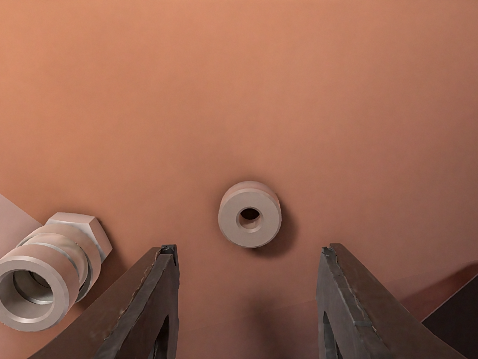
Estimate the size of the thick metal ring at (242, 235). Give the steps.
Actual size ≈ 1.8 cm
Edge pixels: (249, 181), (249, 248)
Size in the image = 248 - 181 = 67 px
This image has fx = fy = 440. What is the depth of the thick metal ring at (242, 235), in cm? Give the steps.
Distance from the camera = focal length * actual size / size in the image = 440 * 1.8 / 67 = 11.8 cm
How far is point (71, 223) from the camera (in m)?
0.12
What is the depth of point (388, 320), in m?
0.06
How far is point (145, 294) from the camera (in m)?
0.07
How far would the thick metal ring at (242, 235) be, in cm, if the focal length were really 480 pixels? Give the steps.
Distance from the camera = focal length * actual size / size in the image = 480 * 1.8 / 67 = 12.9 cm
